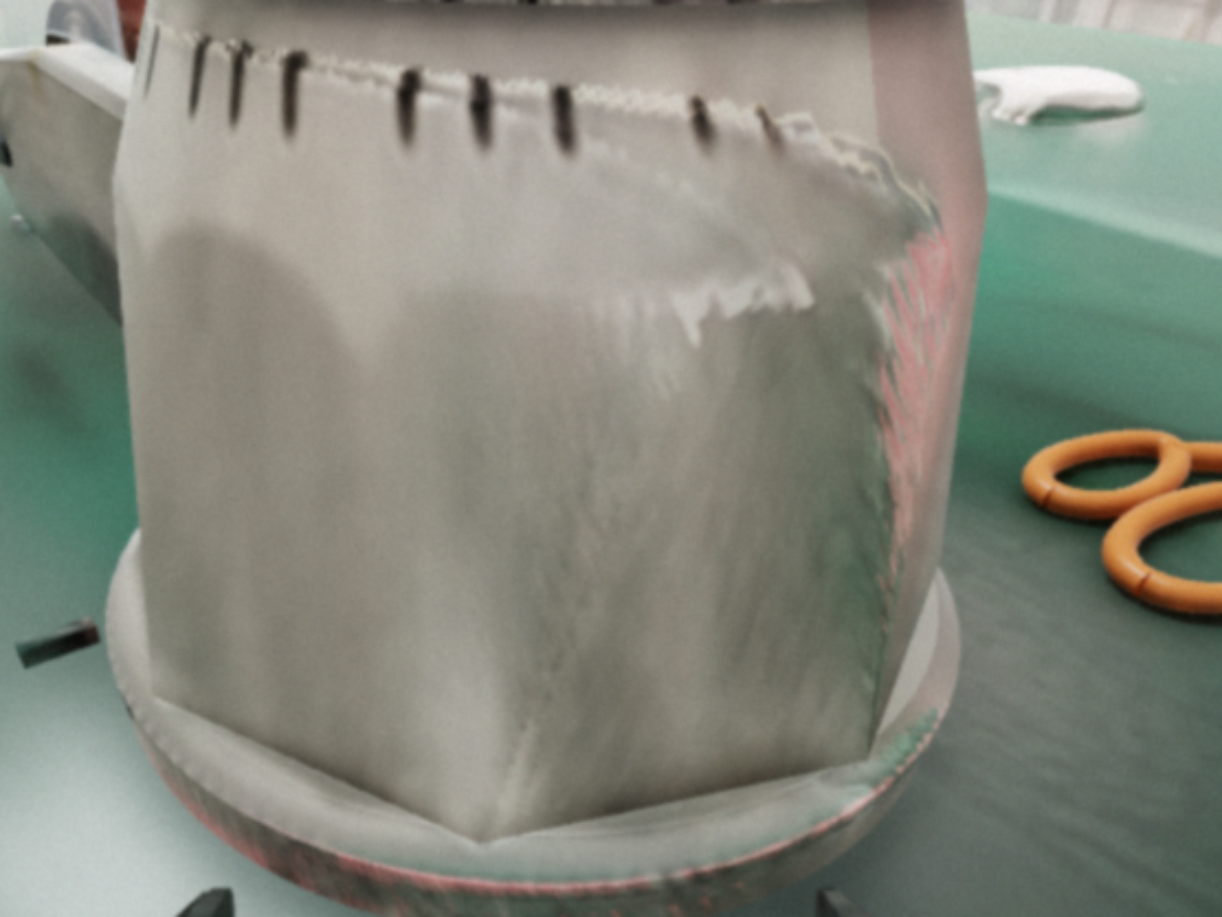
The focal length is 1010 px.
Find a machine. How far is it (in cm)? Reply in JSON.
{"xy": [506, 377], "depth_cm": 11.2}
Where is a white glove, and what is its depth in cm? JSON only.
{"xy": [1007, 93], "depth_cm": 63.8}
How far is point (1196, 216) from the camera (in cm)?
48.1
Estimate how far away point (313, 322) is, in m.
0.116
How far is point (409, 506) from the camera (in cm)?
12.1
